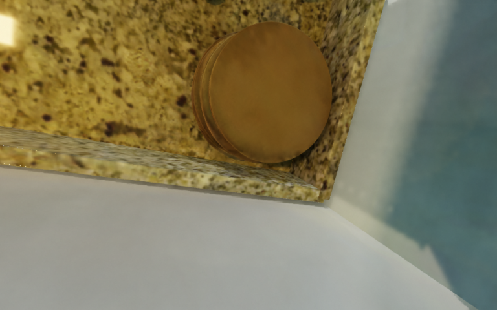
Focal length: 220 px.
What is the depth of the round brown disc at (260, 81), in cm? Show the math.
True span ≈ 17.5 cm
Edge pixels: (224, 45), (317, 138)
Span in the image = √((317 − 224)² + (138 − 45)²) = 132 px
Distance = focal length × true span ÷ span in the image = 220 × 17.5 ÷ 132 = 29.2 cm
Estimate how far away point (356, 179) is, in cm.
29.2
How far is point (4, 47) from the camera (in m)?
0.274
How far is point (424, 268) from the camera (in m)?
0.201
